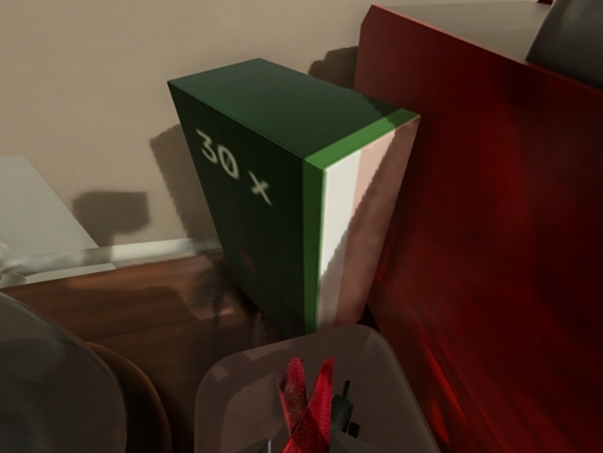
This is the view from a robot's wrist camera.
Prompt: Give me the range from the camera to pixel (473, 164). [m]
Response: 0.096 m

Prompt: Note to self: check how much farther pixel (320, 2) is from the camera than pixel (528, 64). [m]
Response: 0.093 m

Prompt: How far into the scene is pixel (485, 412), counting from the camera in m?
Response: 0.111 m

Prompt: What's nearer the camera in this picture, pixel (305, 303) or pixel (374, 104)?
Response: Pixel (374, 104)

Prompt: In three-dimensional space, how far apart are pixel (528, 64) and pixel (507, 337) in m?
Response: 0.084 m

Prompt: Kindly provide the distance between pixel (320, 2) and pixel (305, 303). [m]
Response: 0.170 m

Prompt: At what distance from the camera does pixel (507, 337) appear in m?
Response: 0.094 m

